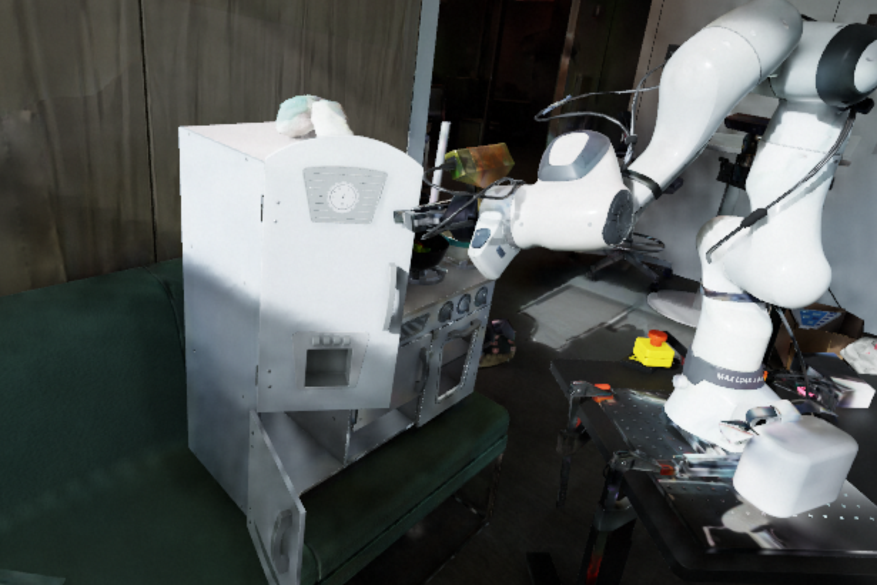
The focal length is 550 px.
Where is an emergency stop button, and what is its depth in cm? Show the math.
Pixel: (649, 350)
Edges: (643, 372), (655, 329)
Size in pixels = √((655 − 643)² + (372 − 329)²) = 45 px
True size ≈ 10.5 cm
Distance = focal length × true size ÷ size in pixels = 550 × 10.5 ÷ 45 = 128.3 cm
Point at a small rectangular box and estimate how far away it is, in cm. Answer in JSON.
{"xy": [849, 394], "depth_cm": 120.8}
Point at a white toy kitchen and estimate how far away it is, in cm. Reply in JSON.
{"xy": [332, 348], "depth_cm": 99.5}
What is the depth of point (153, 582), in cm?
103.5
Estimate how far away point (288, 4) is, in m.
1.58
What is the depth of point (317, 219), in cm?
89.1
